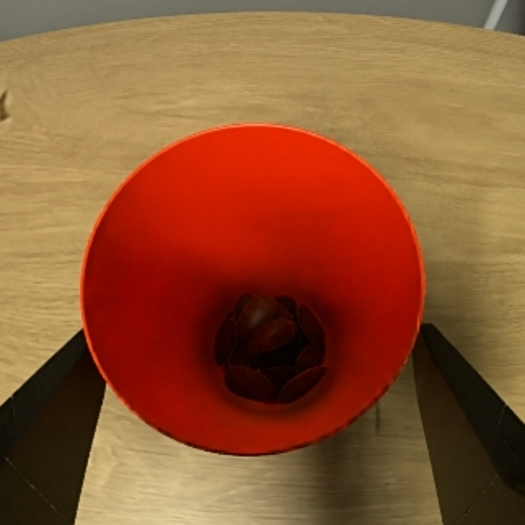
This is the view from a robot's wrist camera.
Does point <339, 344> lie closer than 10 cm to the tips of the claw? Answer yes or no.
yes
